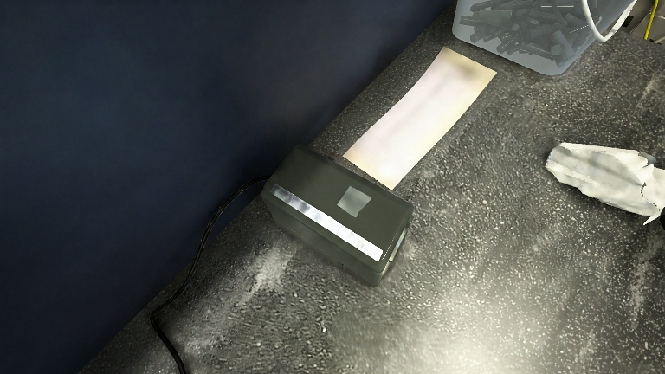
Looking through the camera, the black pencil sharpener seen at 307,194 is about 13.1 in away.
In reality, the black pencil sharpener seen at 307,194 is 6.0 in wide.
The distance from the camera to the black power cord seen at 210,225 is 14.8 in.
